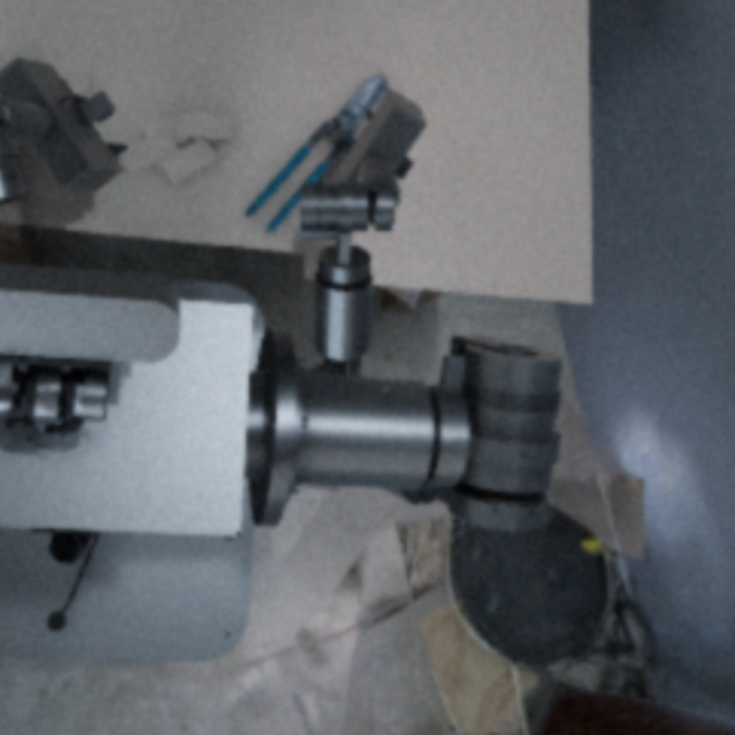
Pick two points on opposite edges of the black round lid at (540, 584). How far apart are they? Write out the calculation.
Real size ≈ 32.0 cm
Opposite edges: (459, 608), (605, 565)
Size in the image = √((605 - 459)² + (608 - 565)²) = 152 px
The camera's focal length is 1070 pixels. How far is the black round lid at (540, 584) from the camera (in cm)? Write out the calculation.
Depth = focal length · real size / size in the image = 1070 · 32.0 / 152 = 225.3 cm
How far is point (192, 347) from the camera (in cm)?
81.3
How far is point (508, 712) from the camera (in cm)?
209.6
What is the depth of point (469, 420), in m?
0.913
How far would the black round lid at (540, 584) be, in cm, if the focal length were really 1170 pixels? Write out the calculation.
Depth = focal length · real size / size in the image = 1170 · 32.0 / 152 = 246.3 cm
